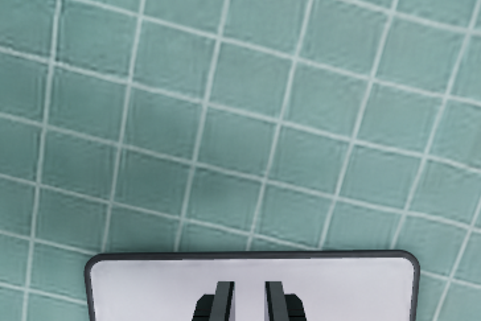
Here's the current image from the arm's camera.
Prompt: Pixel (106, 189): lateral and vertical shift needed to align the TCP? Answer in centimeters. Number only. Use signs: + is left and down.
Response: [9.5, -1.3]

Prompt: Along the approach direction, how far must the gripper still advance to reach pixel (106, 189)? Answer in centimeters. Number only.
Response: 11.7

